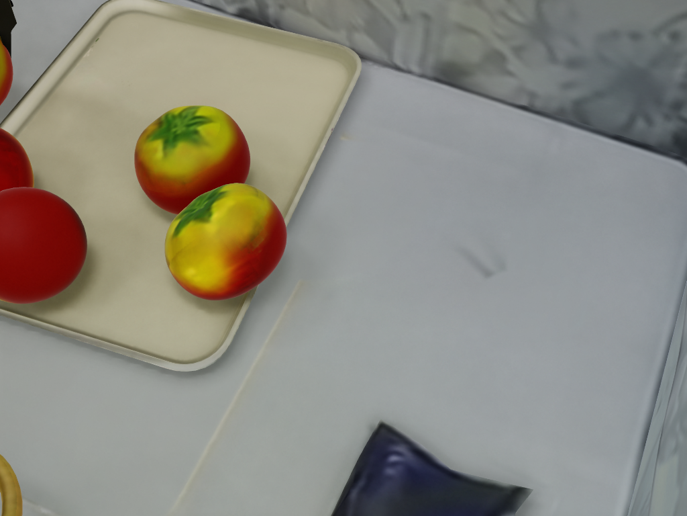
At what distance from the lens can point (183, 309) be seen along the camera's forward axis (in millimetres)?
495

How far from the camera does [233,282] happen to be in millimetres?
459

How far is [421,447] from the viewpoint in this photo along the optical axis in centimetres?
43.5

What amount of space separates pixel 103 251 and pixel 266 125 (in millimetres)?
153

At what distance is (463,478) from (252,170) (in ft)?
0.850

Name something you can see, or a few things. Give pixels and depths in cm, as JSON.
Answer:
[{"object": "red yellow tomato", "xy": [185, 165], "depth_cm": 49.2}]

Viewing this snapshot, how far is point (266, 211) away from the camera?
0.465 metres

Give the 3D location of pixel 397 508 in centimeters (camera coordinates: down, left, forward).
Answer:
(12.5, -2.7, 40.5)

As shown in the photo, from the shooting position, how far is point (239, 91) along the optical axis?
61.4cm

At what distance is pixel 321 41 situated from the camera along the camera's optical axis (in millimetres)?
637

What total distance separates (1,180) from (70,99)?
0.444 feet

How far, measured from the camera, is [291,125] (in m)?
0.594

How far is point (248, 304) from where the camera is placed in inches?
19.19

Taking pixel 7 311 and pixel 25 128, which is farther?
pixel 25 128

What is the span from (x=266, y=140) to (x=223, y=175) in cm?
9.1

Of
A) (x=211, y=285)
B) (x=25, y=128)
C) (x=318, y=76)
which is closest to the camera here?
(x=211, y=285)

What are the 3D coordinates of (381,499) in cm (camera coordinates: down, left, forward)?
(12.1, -1.9, 40.9)

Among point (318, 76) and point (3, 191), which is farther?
point (318, 76)
